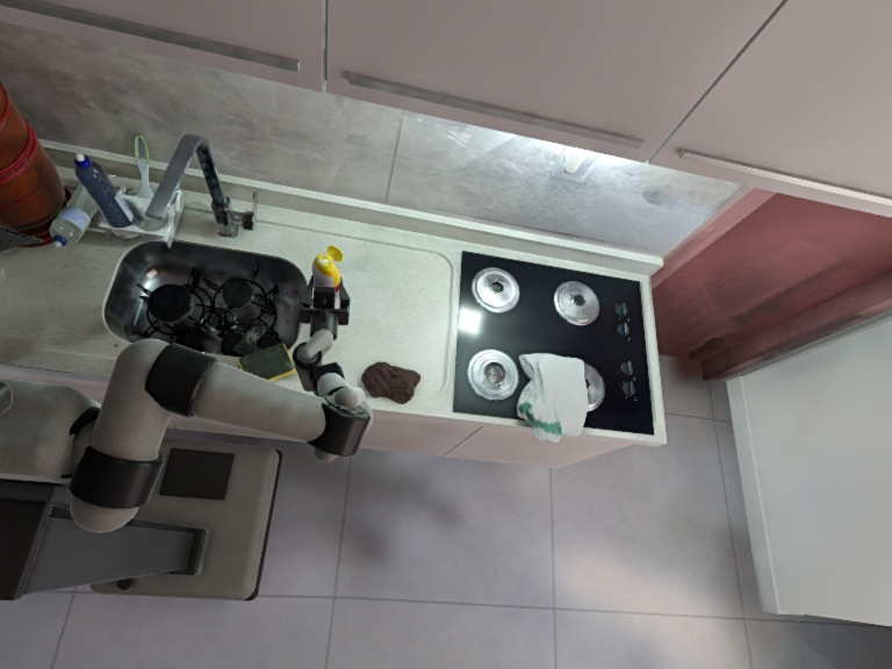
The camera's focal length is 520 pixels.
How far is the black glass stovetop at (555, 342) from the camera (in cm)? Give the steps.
Actual span ≈ 55.9 cm
Opposite edges: (457, 331), (646, 353)
Apparent span = √((646 − 457)² + (353 − 331)²) = 190 px
Distance from the camera = focal length × actual span ÷ apparent span = 520 × 55.9 ÷ 190 = 153.0 cm
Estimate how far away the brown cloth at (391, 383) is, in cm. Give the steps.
Actual span ≈ 13.4 cm
Opposite edges: (362, 375), (414, 390)
Apparent span = √((414 − 362)² + (390 − 375)²) = 54 px
Distance from the camera = focal length × actual span ÷ apparent span = 520 × 13.4 ÷ 54 = 129.0 cm
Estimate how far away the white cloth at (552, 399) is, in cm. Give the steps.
Actual span ≈ 22.9 cm
Opposite edges: (551, 441), (555, 355)
Apparent span = √((555 − 551)² + (441 − 355)²) = 86 px
Distance from the camera = focal length × actual span ÷ apparent span = 520 × 22.9 ÷ 86 = 138.5 cm
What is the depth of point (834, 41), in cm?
55.7
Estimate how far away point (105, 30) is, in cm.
60.3
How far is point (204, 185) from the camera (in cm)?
135.1
